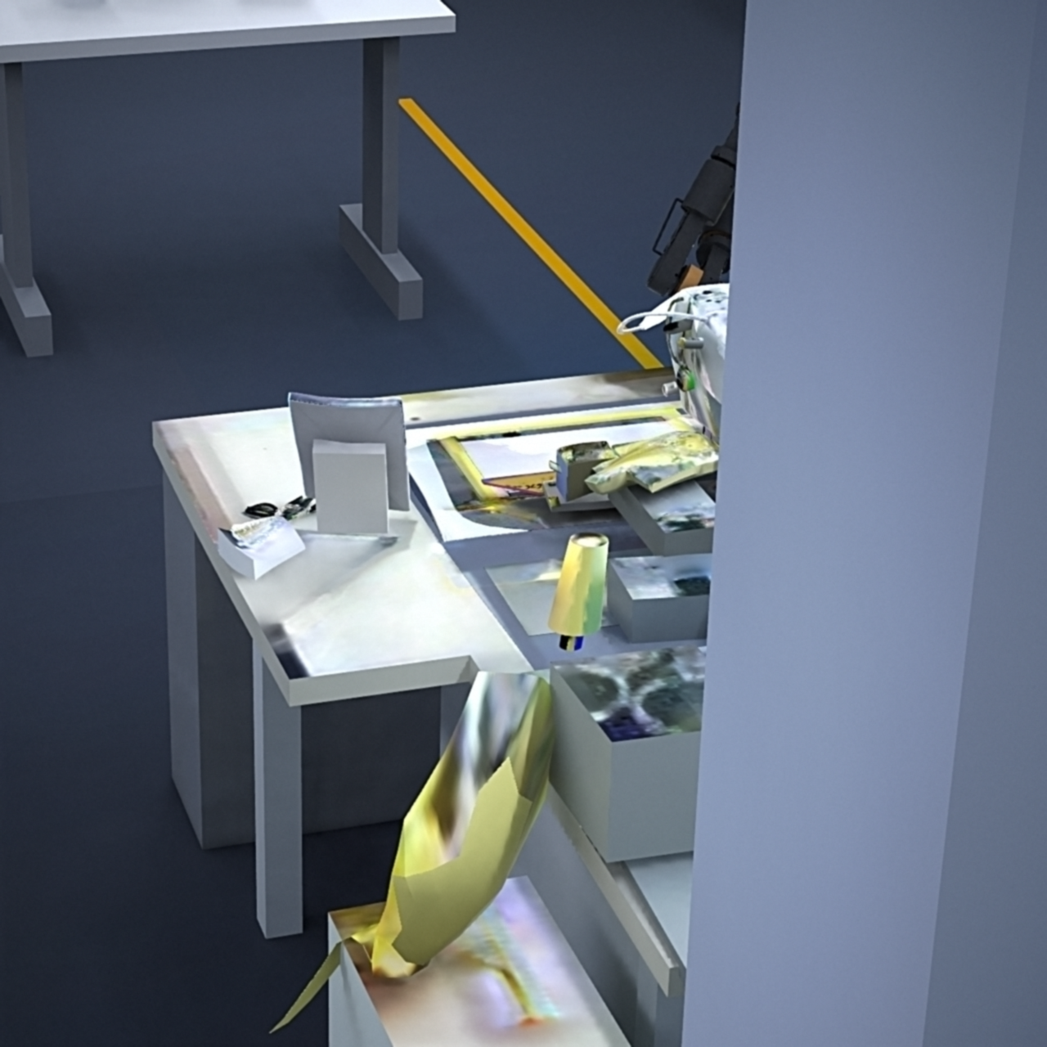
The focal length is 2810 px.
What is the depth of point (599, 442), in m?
4.002
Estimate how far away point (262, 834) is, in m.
4.420
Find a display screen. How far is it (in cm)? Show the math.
Position in the image: (342, 431)
Edge pixels: (300, 465), (408, 458)
Apparent size = √((408 − 300)² + (465 − 458)²) = 108 px
Real size ≈ 15.7 cm
Distance from the camera = focal length × real size ÷ apparent size = 2810 × 15.7 ÷ 108 = 408.5 cm
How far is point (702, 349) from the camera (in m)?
4.026
